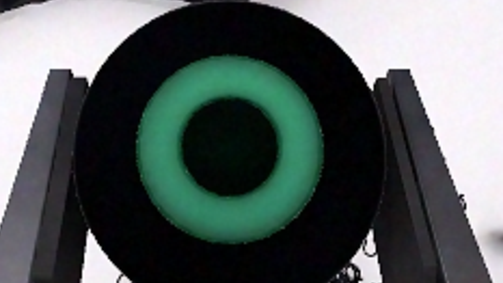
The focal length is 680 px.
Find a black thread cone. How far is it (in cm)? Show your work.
Location: (169, 143)
Endpoints: (73, 158), (385, 158)
Span in pixels = 385 - 73 = 312 px
Actual span ≈ 5.1 cm
Distance = focal length · actual span / span in pixels = 680 · 5.1 / 312 = 11.1 cm
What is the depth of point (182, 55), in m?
0.114
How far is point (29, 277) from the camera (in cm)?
9.8
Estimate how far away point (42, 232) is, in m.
0.104
